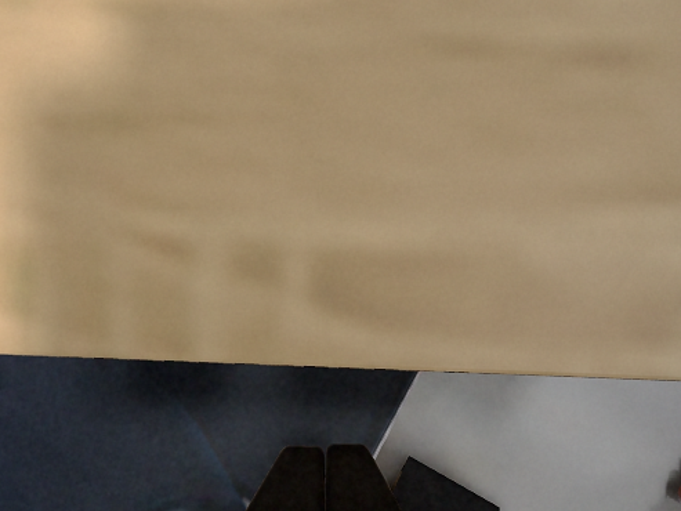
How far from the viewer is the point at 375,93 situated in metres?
0.071

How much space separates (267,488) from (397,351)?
0.018 metres

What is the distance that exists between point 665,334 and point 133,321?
0.046m

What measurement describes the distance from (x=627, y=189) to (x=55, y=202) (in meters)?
0.051

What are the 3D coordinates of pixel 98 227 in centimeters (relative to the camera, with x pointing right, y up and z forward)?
(-2.2, 0.3, 7.8)

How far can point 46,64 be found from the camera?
77 millimetres

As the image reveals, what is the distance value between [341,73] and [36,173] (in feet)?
0.100

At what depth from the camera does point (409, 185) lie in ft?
0.233

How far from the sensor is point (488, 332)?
71 millimetres

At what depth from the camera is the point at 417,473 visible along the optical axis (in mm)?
1129

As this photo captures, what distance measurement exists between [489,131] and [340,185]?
1.3 centimetres

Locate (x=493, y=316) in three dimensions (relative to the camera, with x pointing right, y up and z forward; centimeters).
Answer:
(1.3, -0.5, 7.1)

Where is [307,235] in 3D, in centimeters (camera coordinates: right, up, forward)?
(-0.3, 0.2, 7.3)

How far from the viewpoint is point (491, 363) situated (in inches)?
2.79

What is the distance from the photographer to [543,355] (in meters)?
0.070

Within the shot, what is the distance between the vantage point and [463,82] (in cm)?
6.9

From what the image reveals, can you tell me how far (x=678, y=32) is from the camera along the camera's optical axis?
0.066m
